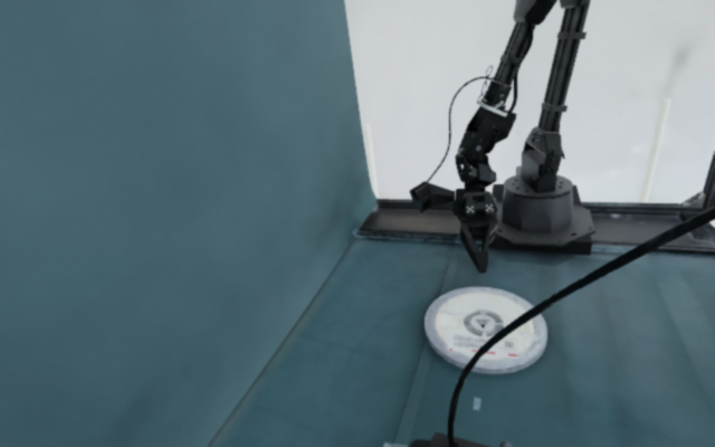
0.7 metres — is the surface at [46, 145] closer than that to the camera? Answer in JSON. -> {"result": true}
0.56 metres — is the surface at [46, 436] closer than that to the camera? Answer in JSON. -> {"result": true}
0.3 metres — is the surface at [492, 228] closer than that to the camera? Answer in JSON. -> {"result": false}
